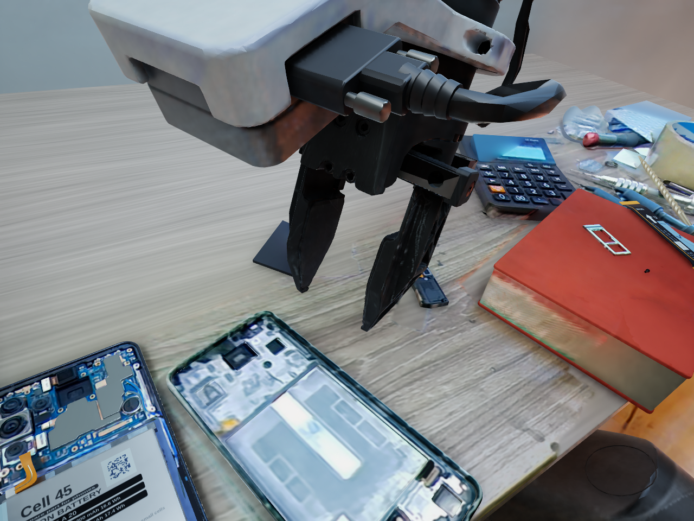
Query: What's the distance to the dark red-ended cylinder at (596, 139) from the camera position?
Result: I'd estimate 52.1 cm.
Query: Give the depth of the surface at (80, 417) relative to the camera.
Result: 19.8 cm, roughly.
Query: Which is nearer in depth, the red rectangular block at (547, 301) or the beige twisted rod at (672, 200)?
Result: The red rectangular block is closest.
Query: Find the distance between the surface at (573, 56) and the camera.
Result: The camera is 102.7 cm from the surface at (573, 56).
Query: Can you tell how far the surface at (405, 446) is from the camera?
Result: The surface at (405, 446) sits about 20.7 cm away.
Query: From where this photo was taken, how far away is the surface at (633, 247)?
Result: 30.0 cm or so.
